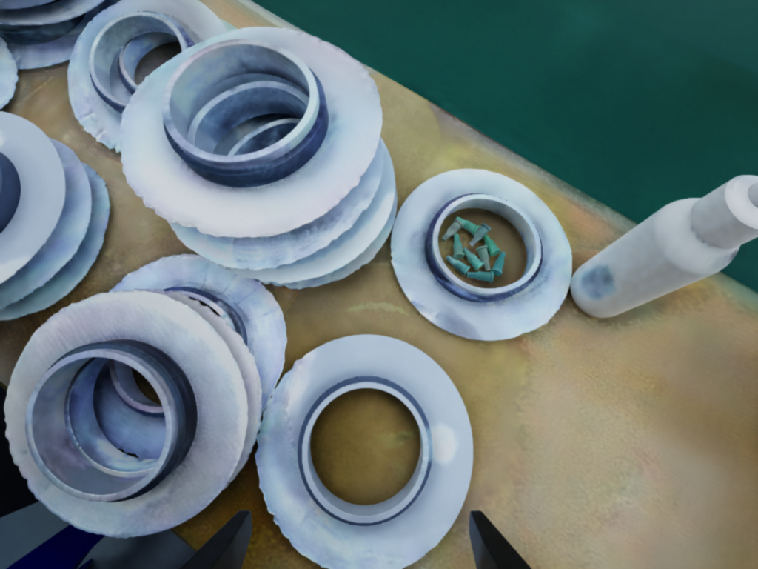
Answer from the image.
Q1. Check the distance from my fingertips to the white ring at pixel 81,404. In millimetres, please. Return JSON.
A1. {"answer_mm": 143}

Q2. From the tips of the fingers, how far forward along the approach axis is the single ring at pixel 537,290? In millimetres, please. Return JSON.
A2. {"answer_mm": 81}

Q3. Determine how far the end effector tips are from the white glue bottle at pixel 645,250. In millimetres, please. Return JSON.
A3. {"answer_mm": 165}

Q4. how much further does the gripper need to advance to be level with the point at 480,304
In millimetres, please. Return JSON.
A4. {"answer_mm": 77}

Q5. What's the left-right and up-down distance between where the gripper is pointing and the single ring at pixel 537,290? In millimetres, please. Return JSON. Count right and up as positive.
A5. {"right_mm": 102, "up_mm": 74}

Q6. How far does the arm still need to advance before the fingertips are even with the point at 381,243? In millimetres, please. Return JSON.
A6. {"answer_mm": 73}

